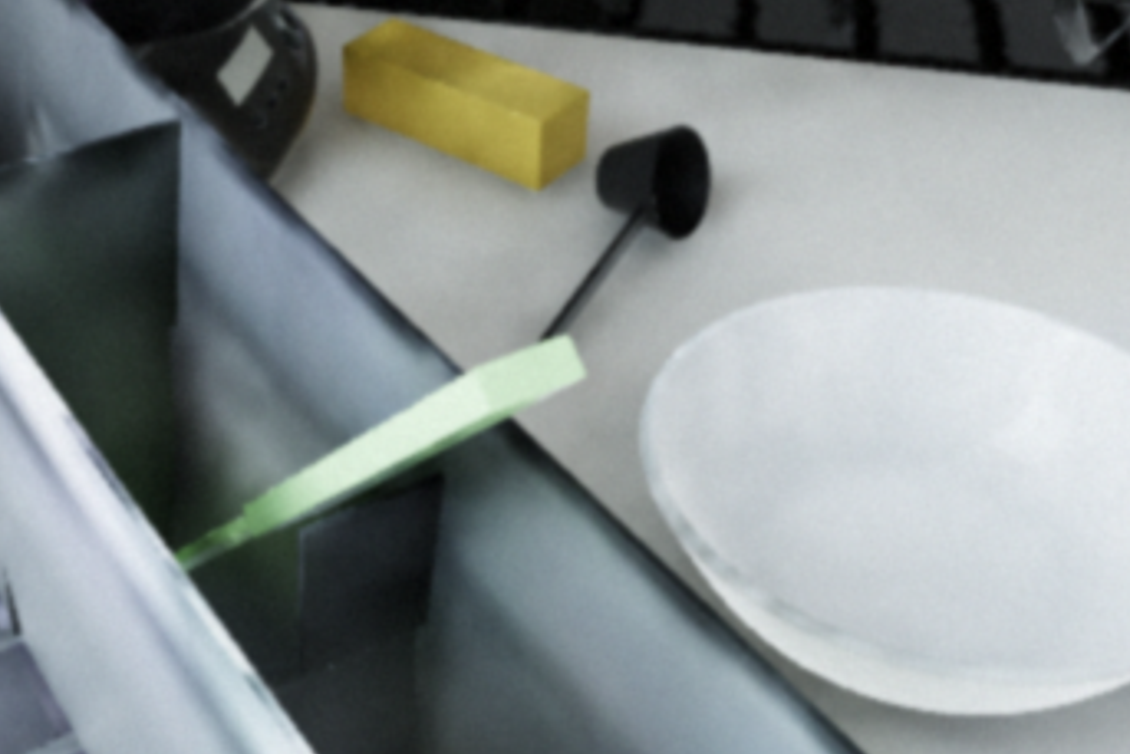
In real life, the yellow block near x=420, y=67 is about 8.9cm long.
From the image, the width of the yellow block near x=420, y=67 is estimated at 3.8cm.
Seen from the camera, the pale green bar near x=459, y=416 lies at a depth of 18.3cm.
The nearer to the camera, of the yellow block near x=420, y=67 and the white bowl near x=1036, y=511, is the white bowl.
